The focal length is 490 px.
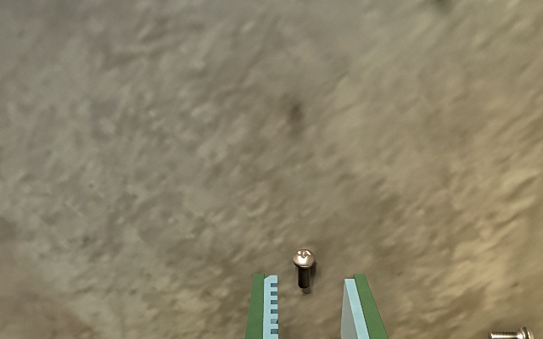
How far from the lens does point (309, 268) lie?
0.183 meters

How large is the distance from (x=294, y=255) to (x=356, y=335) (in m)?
0.053

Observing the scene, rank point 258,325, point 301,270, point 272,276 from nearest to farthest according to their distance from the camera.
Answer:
point 258,325
point 272,276
point 301,270

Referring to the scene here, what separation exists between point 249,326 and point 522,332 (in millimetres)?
126

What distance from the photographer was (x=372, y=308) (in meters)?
0.139

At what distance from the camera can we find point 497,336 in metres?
0.197

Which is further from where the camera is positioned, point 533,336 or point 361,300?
point 533,336

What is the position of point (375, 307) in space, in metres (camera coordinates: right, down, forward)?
(0.030, 0.039, 0.140)

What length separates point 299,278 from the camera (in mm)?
185

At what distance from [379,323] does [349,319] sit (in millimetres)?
13

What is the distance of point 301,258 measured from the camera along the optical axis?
0.584 feet

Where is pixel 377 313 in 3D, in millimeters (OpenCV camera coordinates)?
(30, 40, 137)

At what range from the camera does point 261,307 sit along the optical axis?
140 millimetres

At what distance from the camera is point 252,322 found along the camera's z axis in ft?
0.439

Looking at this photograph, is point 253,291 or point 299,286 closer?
point 253,291

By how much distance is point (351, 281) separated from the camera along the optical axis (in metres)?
0.152

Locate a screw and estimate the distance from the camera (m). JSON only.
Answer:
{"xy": [303, 263], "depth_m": 0.177}
